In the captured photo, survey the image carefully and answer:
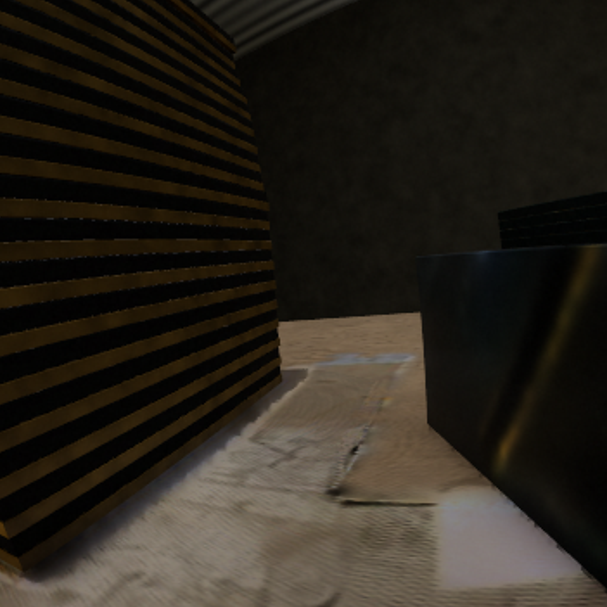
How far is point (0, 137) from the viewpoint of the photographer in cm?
9.6

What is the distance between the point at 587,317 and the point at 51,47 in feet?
0.56

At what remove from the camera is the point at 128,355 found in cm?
14.5

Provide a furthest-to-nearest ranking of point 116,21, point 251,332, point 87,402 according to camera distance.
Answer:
1. point 251,332
2. point 116,21
3. point 87,402

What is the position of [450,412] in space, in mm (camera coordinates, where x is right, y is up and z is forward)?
(55, -41, 155)

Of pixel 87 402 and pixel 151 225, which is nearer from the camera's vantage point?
pixel 87 402

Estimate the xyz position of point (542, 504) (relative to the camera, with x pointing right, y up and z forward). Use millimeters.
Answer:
(62, -52, 94)

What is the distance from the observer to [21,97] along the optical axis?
0.334 ft

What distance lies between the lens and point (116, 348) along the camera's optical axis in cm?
14.0

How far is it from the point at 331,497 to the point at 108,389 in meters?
0.08

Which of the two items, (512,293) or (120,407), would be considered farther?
(120,407)

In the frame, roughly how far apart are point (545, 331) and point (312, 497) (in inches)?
3.52

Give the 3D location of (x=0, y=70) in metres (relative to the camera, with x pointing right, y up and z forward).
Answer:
(-0.088, 0.069, 0.094)

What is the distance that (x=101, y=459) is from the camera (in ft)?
0.42

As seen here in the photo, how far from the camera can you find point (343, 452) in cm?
16.8

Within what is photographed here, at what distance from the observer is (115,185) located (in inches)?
5.60

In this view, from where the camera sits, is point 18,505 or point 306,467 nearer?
point 18,505

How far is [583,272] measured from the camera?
0.08m

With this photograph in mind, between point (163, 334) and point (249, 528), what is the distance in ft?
0.27

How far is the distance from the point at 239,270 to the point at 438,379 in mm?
118

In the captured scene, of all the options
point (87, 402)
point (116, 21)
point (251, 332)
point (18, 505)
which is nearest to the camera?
point (18, 505)

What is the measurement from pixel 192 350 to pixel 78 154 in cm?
9.6

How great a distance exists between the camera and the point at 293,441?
0.18 metres
